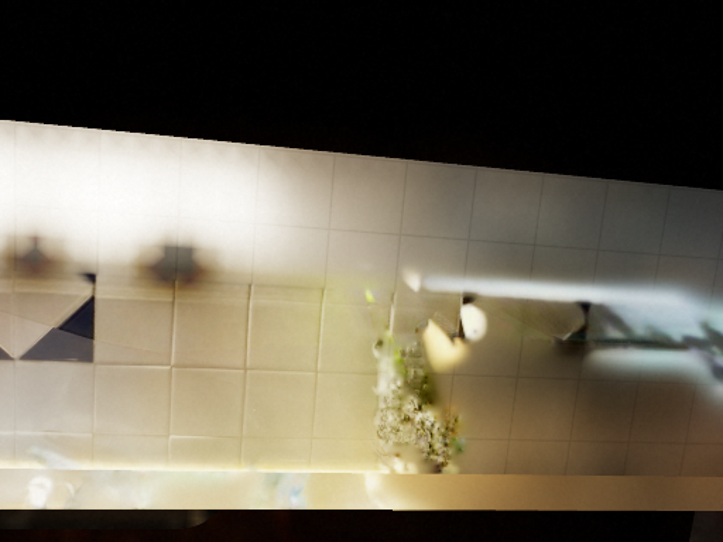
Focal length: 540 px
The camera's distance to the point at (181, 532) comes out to 1.46 meters.
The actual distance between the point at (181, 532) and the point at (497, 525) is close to 0.90 meters.
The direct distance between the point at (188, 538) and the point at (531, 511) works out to 0.98 meters.
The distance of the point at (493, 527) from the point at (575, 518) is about 0.26 meters.
